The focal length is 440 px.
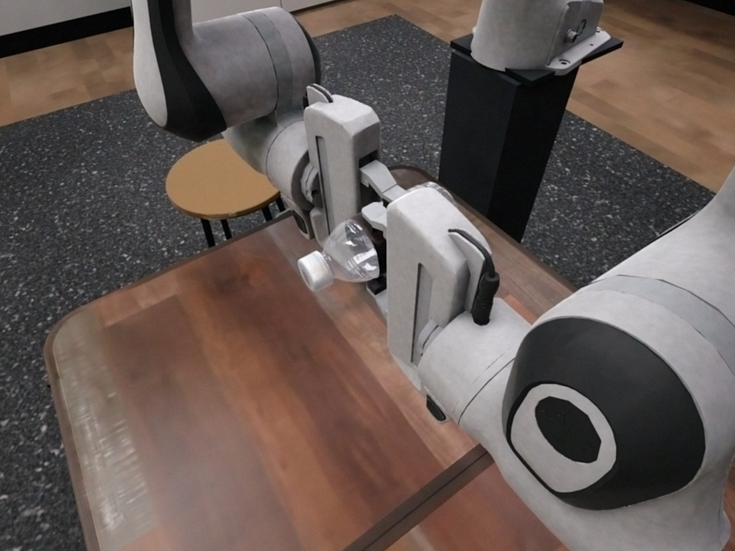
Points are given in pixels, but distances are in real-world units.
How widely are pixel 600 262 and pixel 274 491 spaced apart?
139.9cm

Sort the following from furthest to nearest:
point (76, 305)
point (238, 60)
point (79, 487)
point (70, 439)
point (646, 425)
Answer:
point (76, 305)
point (70, 439)
point (79, 487)
point (238, 60)
point (646, 425)

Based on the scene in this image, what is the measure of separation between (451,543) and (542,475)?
0.22m

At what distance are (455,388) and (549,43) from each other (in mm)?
541

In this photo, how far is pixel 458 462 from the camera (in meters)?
0.43

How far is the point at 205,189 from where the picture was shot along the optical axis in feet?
3.63

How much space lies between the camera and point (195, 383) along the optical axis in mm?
501

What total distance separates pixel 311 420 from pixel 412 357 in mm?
146

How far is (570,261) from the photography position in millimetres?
1489

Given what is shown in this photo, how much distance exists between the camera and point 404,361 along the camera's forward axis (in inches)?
16.41

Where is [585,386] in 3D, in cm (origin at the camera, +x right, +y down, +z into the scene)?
(9.2, 4.7, 18.4)

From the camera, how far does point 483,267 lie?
0.26 m

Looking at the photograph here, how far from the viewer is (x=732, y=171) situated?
22.3 centimetres

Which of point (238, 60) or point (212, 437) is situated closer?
point (238, 60)

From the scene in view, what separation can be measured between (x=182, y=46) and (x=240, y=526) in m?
0.43

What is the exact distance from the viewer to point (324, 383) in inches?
19.51

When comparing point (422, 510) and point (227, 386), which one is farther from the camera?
point (227, 386)

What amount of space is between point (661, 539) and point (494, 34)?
62.9 cm

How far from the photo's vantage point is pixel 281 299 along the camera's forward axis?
574 millimetres

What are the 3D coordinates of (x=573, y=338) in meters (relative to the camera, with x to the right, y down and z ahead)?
(0.091, 0.028, 0.193)

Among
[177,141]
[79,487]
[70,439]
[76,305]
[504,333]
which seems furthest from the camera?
[177,141]

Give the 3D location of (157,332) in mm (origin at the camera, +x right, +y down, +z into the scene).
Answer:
(-263, 72, 548)

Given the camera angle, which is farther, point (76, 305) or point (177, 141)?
point (177, 141)
